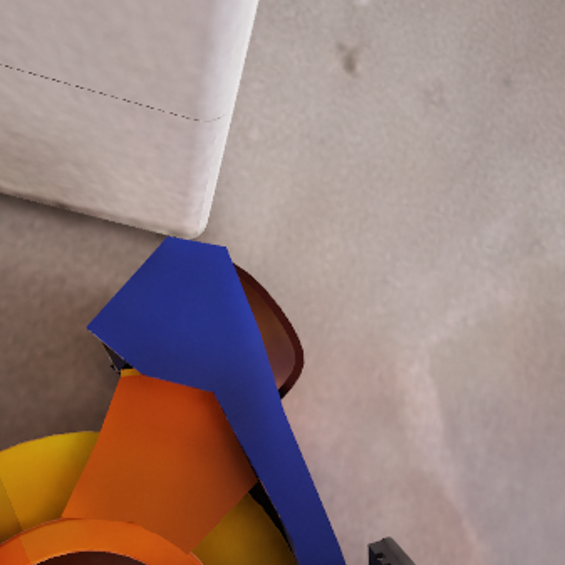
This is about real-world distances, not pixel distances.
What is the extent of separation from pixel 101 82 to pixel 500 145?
7.80 inches

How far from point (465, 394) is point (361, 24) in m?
0.180

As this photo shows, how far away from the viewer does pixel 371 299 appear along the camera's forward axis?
0.224 meters

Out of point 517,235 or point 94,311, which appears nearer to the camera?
point 94,311

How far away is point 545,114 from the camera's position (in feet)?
0.921

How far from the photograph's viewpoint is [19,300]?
0.623 feet

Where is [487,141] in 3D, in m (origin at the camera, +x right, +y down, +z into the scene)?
(0.095, -0.063, 0.266)

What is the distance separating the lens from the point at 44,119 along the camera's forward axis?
0.501ft

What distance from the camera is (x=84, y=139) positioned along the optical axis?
0.520ft

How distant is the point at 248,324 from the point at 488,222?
154 mm

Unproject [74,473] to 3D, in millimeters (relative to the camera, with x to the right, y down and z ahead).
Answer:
(-53, 49, 126)

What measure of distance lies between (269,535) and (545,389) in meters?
0.152

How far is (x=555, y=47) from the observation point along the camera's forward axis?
0.298 m

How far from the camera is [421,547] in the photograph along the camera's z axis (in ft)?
0.633

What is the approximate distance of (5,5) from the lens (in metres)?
0.118
